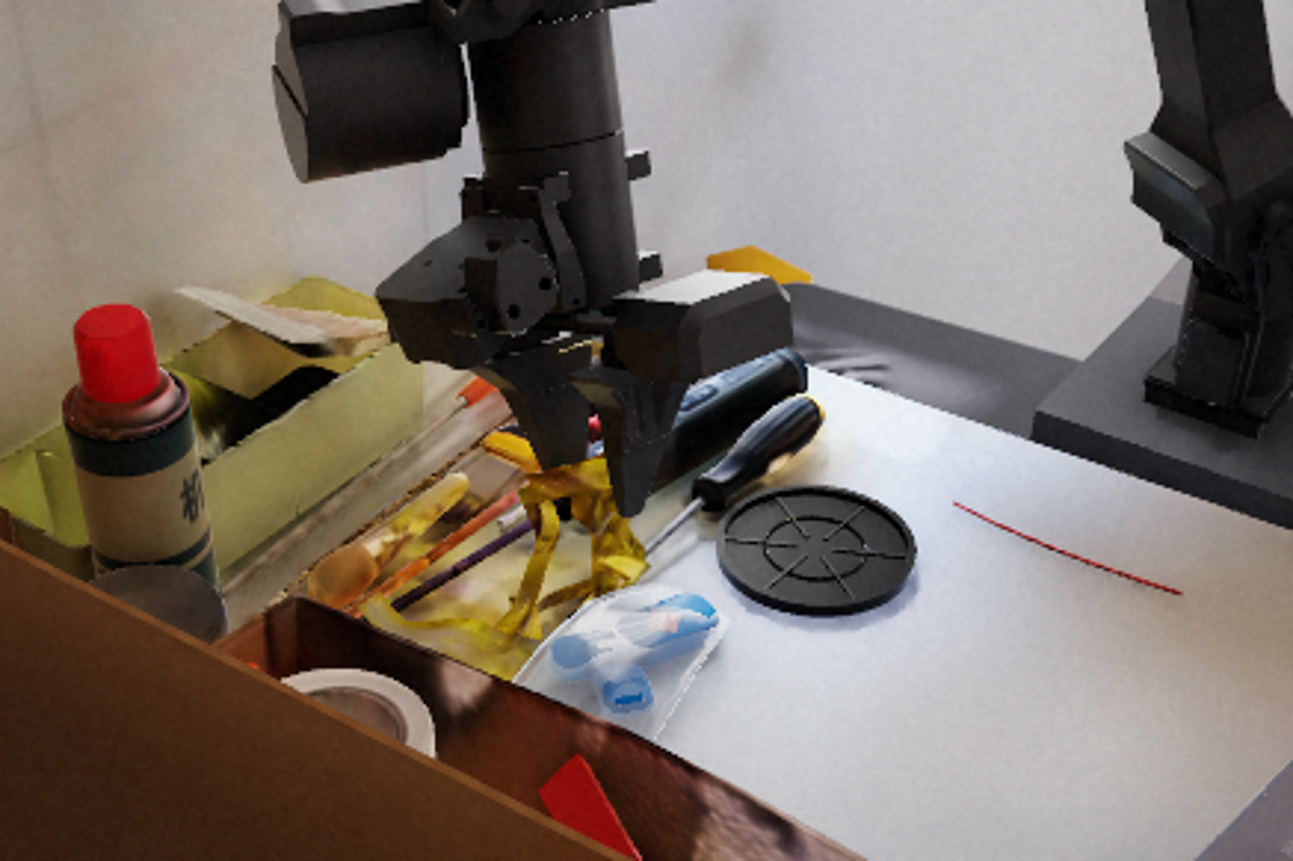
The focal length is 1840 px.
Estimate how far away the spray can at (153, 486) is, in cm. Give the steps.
Actual size ≈ 4.9 cm
Edges: (80, 499), (203, 478)
Size in pixels = √((203 − 80)² + (499 − 478)²) = 125 px
Distance from the camera = focal length × actual size ÷ size in pixels = 1840 × 4.9 ÷ 125 = 72.1 cm
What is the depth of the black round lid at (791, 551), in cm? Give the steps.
Actual size ≈ 9.0 cm
Edges: (716, 551), (916, 551)
Size in pixels = 916 − 716 = 200 px
Distance from the camera = focal length × actual size ÷ size in pixels = 1840 × 9.0 ÷ 200 = 82.8 cm
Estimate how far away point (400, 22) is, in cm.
67.9
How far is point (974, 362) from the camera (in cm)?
115.3
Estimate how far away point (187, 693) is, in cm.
35.8
